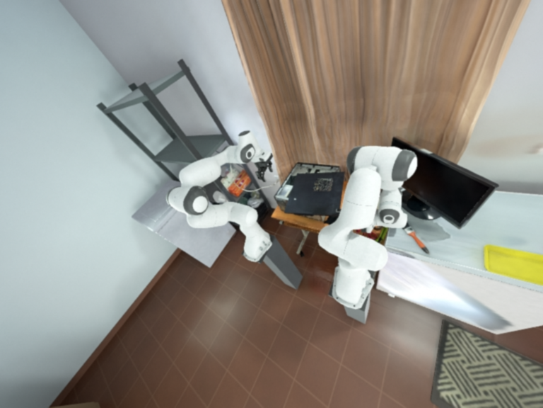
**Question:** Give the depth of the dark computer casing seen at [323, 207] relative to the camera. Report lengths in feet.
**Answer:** 4.0

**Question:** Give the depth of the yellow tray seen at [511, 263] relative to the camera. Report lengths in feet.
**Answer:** 2.6

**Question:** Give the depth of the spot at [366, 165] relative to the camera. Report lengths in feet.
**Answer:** 2.1

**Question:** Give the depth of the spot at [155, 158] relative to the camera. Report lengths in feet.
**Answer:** 6.6

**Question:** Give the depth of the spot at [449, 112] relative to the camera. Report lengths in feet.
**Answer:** 2.7

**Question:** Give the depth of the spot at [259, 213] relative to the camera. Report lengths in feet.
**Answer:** 7.7

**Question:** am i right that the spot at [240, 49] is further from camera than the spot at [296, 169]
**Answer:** no

